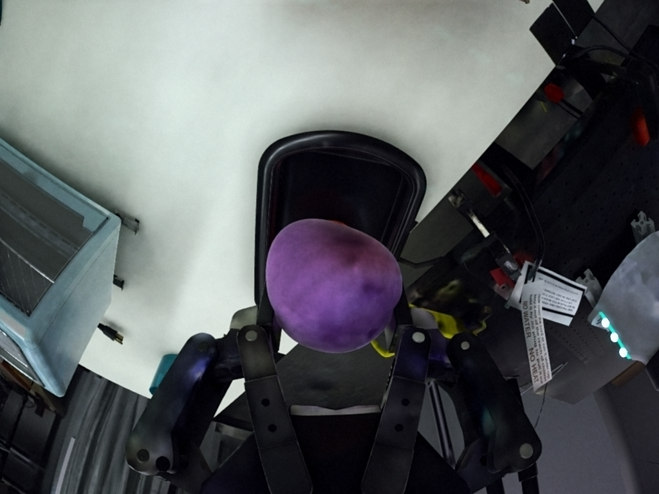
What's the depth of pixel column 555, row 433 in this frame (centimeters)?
105.4
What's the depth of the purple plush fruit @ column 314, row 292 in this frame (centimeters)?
10.6
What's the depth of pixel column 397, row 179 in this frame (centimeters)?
27.8
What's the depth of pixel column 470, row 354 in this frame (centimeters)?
9.5
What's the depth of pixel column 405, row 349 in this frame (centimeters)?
9.8
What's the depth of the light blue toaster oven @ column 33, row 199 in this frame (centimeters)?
19.0
